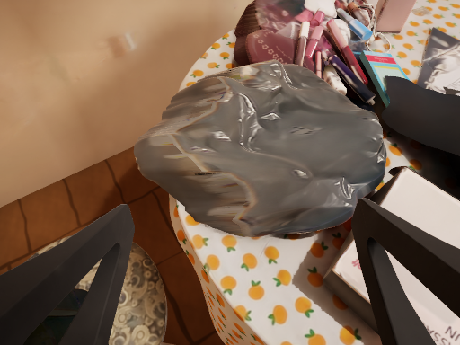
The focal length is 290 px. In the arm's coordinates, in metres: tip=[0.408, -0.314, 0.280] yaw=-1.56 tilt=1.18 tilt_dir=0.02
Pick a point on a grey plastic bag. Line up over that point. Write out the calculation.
Grey plastic bag: at (296, 172)
Where the gripper would land: (240, 304)
Offset right in the image ≈ 0.059 m
Offset up in the image ≈ 0.118 m
Image right, in the arm's axes = (cos(yaw), sin(yaw)) = (cos(-1.56), sin(-1.56)) = (0.011, -1.000)
Image up, in the arm's axes = (-sin(yaw), cos(yaw)) = (1.000, 0.011)
Move = offset right × image right + offset up × image up = 0.059 × (0.011, -1.000) + 0.118 × (1.000, 0.011) = (0.119, -0.058) m
New position = tip + move = (0.408, -0.314) + (0.119, -0.058) = (0.527, -0.372) m
Length of the move = √(0.119² + (-0.058)²) = 0.132 m
Lined up before moving (within 0.02 m)? 0.132 ≥ 0.02, so no
